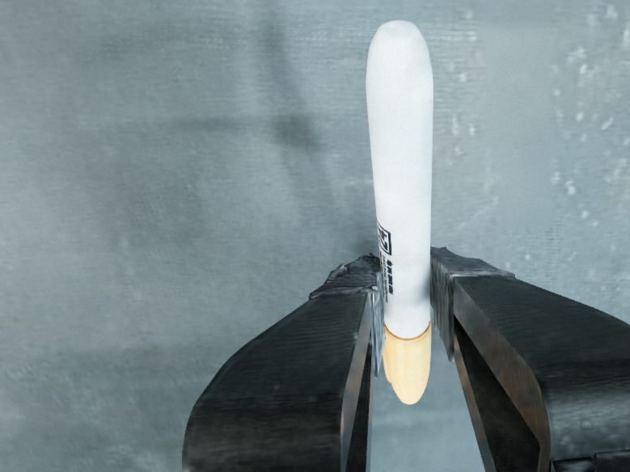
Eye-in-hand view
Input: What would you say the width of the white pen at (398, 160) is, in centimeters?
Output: 1.1 cm.
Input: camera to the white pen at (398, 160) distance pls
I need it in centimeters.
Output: 9.6 cm.
